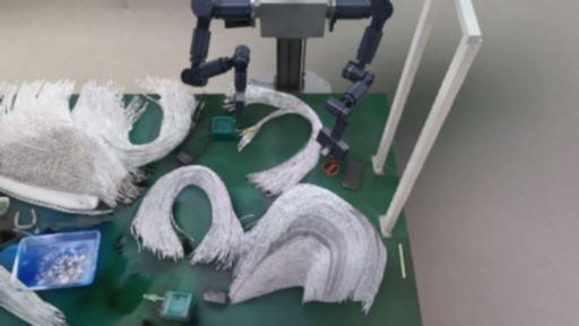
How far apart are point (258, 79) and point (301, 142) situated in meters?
0.82

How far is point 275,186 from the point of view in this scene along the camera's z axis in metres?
2.29

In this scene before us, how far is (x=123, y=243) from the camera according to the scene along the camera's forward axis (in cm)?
215.8

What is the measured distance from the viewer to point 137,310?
6.597 ft

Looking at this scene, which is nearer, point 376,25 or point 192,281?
point 192,281

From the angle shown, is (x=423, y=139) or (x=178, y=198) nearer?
(x=423, y=139)

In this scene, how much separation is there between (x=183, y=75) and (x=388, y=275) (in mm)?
1270

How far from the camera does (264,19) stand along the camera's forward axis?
87.13 inches

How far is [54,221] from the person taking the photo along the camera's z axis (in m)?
2.21

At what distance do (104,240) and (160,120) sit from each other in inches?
26.12

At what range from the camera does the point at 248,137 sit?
246.1 centimetres

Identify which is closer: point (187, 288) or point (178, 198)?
point (187, 288)

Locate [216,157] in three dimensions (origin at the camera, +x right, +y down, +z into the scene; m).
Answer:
(-0.350, -0.024, 2.396)

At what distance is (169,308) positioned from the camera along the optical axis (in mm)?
1958

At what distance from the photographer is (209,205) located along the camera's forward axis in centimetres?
226.3

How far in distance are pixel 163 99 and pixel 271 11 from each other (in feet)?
2.41

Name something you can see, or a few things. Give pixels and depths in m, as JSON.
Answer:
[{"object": "white post", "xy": [389, 134], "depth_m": 2.135}, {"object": "blue tray", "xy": [27, 262], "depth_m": 2.104}, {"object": "teal machine", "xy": [224, 127], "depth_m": 2.422}]

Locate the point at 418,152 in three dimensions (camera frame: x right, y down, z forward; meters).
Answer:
(0.435, -0.036, 1.676)
